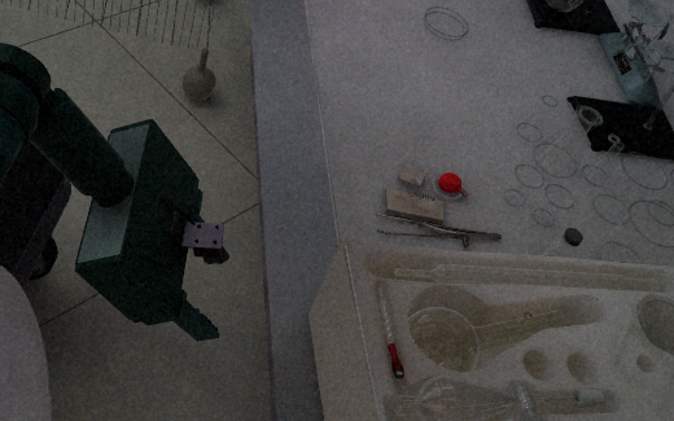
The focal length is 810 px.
From the camera, how far is the clear glass separating funnel at x=464, y=408? Give it in m.
0.79
Report the depth value at pixel x=408, y=174. Give it in m.
1.23
Which of the black-based retort stand at x=583, y=21 and pixel x=459, y=209 is at the front, depth-wise?
pixel x=459, y=209
how far between pixel x=432, y=73 and the black-based retort stand at x=583, y=21
Give it in m.
0.43
what is distance of pixel x=432, y=73 to the camera
Give it in m.
1.42
Estimate depth: pixel x=213, y=200. Give it in m.
2.10
How far away from the viewer does pixel x=215, y=13 sit? Give it in m.
2.60
